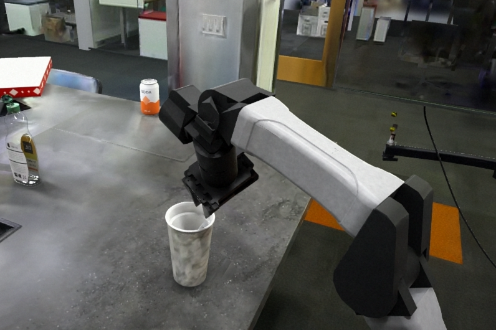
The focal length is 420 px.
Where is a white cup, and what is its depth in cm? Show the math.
Position in the image: (182, 246)
Opposite edges: (190, 201), (190, 287)
Apparent size = 287 - 201 = 86 px
Actual size ≈ 16.4 cm
Distance = focal length · actual size / apparent size = 420 · 16.4 / 86 = 80.1 cm
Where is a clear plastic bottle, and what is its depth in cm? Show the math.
Position in the image: (20, 167)
Opposite edges: (8, 95), (30, 185)
Apparent size = √((30 - 8)² + (185 - 95)²) = 93 px
Actual size ≈ 24.1 cm
Distance = focal length · actual size / apparent size = 420 · 24.1 / 93 = 108.8 cm
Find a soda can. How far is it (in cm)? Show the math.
Position in the image: (148, 96)
Opposite edges: (148, 79), (150, 115)
Apparent size = √((150 - 148)² + (115 - 79)²) = 36 px
Actual size ≈ 13.3 cm
Distance = focal length · actual size / apparent size = 420 · 13.3 / 36 = 155.2 cm
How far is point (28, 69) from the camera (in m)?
1.88
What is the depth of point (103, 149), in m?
1.31
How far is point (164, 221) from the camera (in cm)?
99.7
